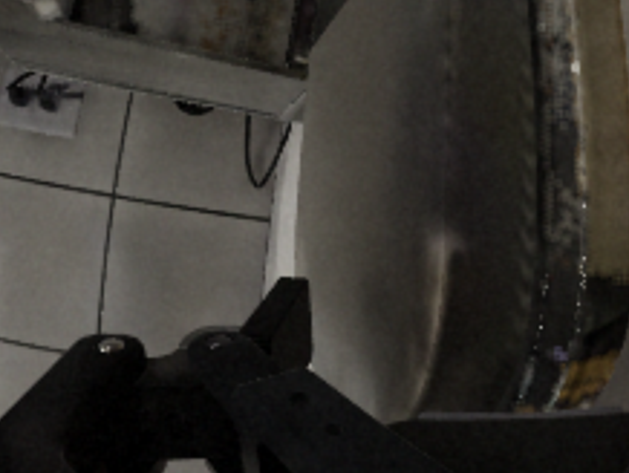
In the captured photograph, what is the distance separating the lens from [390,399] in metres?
0.135

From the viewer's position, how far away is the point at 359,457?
2.57 inches

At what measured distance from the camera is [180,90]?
1.722 ft

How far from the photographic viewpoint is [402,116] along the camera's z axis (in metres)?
0.130

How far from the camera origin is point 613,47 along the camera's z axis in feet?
0.360

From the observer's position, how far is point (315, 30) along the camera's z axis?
0.422 meters

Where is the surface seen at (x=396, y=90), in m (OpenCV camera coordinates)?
(0.019, -0.033, 0.135)

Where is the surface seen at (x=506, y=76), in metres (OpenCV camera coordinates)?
(0.037, -0.031, 0.110)

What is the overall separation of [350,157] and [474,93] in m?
0.070

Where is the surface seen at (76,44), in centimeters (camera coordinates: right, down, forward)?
(-18.8, -13.7, 42.7)

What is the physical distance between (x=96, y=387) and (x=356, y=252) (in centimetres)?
9.1

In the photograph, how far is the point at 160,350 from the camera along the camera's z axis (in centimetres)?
74.5

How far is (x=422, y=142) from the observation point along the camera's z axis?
0.117 meters

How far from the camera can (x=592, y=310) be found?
0.356ft

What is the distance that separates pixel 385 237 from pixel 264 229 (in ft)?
2.092
